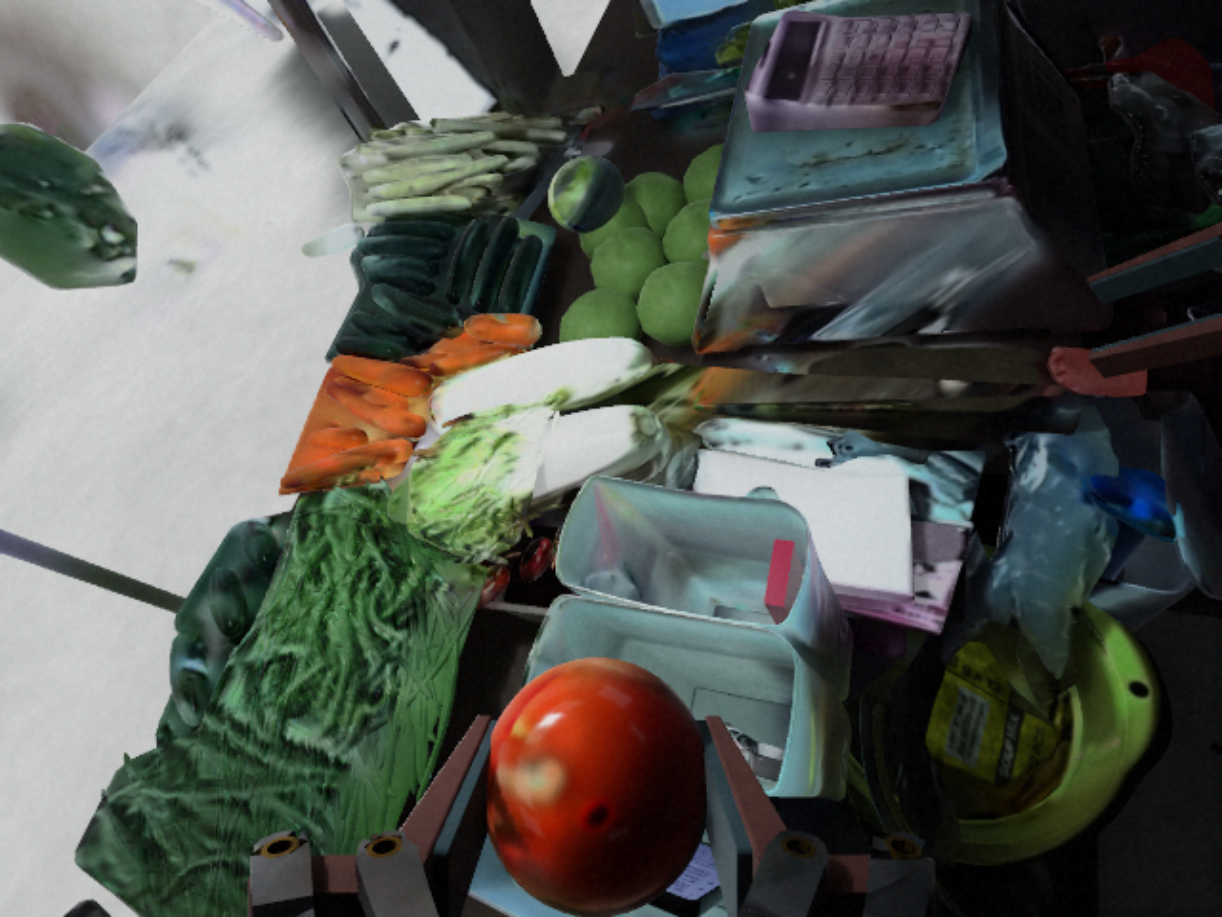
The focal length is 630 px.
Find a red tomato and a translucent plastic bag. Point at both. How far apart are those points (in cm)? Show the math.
Red tomato: at (562, 761), depth ≈ 14.6 cm
Translucent plastic bag: at (1056, 556), depth ≈ 50.6 cm
Difference in the image plane ≈ 37.1 cm
Depth difference = 50.6 − 14.6 = 36.0 cm
Straight-line distance = √(difference in the image plane² + depth difference²) = √(37.1² + 36.0²) = 51.7 cm
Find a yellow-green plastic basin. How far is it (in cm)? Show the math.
Pixel: (1108, 646)
Opposite edges: (1014, 865), (1144, 643)
Size in pixels = √((1144 − 1014)² + (865 − 643)²) = 257 px
True size ≈ 20.1 cm
Distance from the camera = focal length × true size ÷ size in pixels = 630 × 20.1 ÷ 257 = 49.3 cm
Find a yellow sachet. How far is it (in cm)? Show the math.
Pixel: (993, 730)
Opposite edges: (932, 712), (1036, 767)
Size in pixels = √((1036 − 932)² + (767 − 712)²) = 118 px
True size ≈ 9.8 cm
Distance from the camera = focal length × true size ÷ size in pixels = 630 × 9.8 ÷ 118 = 52.3 cm
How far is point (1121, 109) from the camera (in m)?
0.56
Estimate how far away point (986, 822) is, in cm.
53.4
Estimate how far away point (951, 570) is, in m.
0.52
